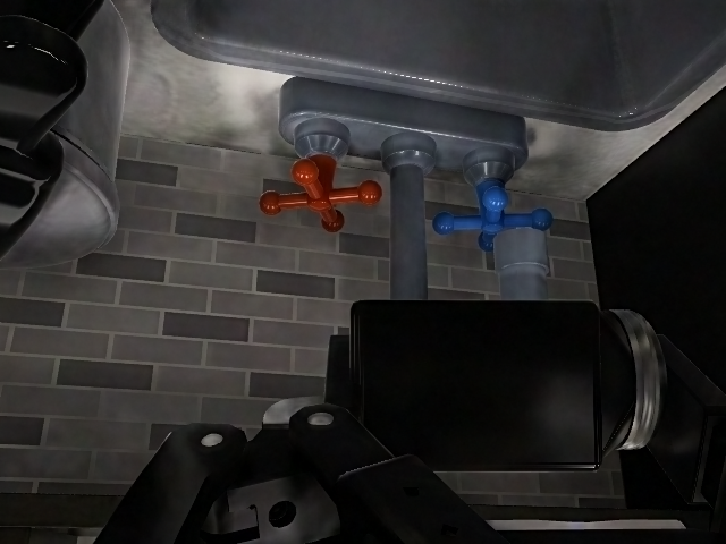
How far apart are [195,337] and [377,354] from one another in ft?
0.757

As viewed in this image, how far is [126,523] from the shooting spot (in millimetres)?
96

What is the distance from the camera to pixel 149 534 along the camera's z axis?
93 millimetres

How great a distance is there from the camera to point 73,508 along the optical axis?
0.199 m

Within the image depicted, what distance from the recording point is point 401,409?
0.139 metres

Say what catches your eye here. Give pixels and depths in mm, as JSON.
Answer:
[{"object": "black container", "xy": [440, 410], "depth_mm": 139}]

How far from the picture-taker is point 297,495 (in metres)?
0.118

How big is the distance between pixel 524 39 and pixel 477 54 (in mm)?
28

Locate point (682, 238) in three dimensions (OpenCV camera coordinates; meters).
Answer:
(0.167, -0.017, 0.361)

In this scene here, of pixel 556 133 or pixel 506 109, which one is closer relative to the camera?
pixel 506 109

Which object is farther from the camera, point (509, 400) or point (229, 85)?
point (229, 85)

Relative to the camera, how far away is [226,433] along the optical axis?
0.118 meters

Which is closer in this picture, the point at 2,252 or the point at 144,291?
the point at 2,252

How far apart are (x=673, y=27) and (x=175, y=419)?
303mm

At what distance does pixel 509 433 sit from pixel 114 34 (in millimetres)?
235

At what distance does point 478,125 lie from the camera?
350 millimetres

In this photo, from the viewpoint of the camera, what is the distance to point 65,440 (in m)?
0.319

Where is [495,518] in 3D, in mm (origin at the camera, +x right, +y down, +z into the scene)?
(44, 82, 231)
